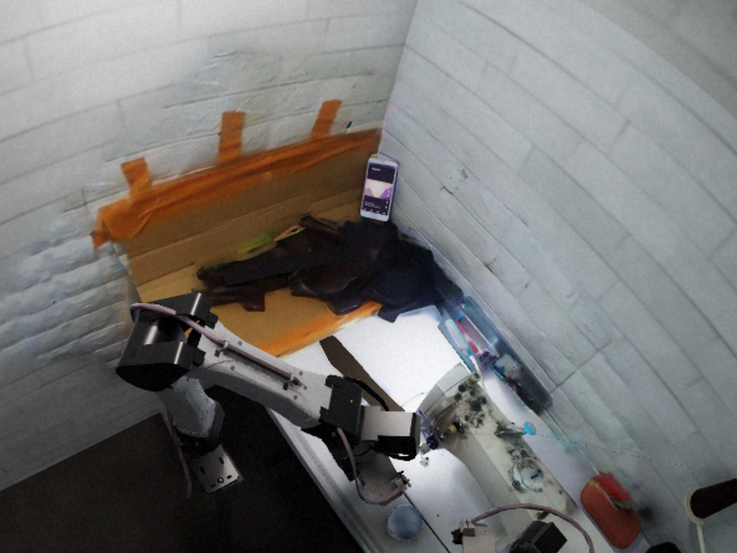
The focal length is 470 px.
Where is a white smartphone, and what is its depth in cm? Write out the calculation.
Pixel: (382, 177)
Endpoints: (374, 219), (383, 160)
Size in the image = √((383 − 374)² + (219 − 160)²) = 60 px
True size ≈ 15.7 cm
Depth = focal length × true size / size in the image = 470 × 15.7 / 60 = 123.0 cm
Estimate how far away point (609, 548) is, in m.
0.639
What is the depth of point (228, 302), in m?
1.016
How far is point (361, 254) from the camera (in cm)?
113.4
